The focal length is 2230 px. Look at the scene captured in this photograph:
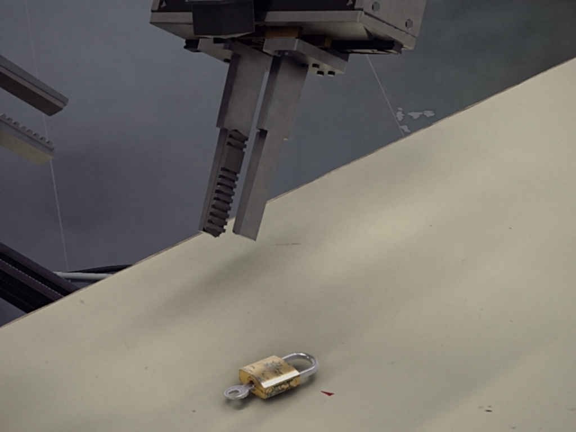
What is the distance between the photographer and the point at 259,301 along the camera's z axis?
1.277 meters

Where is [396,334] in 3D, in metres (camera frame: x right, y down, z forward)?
(0.061, 0.067, 1.250)

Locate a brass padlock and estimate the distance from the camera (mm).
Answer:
(273, 380), 1188 mm

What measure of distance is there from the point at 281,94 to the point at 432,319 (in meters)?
0.190

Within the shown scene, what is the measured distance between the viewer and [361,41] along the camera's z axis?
113.1cm

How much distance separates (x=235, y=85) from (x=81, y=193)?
1776 mm

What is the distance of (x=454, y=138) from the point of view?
1460mm

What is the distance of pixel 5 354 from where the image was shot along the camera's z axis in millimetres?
1221

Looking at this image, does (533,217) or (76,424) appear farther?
(533,217)

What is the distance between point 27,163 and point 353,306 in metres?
1.765

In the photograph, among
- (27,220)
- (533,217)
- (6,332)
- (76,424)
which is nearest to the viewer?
(76,424)

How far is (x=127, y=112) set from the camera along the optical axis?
3132 mm

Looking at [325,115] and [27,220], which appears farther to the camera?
[325,115]

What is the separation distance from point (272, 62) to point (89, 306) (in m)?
0.205

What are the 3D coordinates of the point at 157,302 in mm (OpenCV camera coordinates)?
(-74, 50, 1272)

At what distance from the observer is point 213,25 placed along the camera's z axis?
3.702ft

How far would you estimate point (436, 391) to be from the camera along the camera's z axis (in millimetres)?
1202

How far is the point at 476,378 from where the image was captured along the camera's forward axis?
121.4 cm
